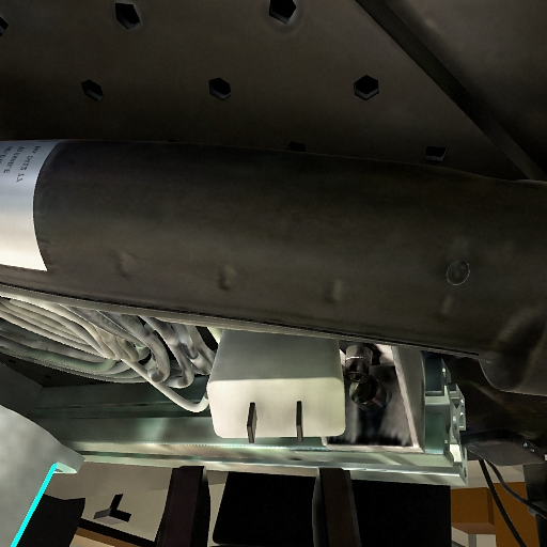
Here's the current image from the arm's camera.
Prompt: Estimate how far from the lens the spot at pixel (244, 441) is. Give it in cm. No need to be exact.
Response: About 21 centimetres

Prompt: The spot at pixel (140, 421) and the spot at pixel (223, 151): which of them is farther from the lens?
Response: The spot at pixel (140, 421)

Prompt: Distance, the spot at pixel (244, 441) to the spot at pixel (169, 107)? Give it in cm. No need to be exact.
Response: About 16 centimetres

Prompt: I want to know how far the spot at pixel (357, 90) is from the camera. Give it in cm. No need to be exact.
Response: About 11 centimetres

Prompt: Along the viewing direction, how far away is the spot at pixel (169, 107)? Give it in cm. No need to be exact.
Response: About 12 centimetres

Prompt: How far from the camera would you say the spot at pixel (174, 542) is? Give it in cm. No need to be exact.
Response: About 9 centimetres

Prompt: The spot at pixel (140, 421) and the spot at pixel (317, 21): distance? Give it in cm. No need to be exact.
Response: About 23 centimetres

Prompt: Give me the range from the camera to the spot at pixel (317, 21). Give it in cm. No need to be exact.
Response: About 10 centimetres

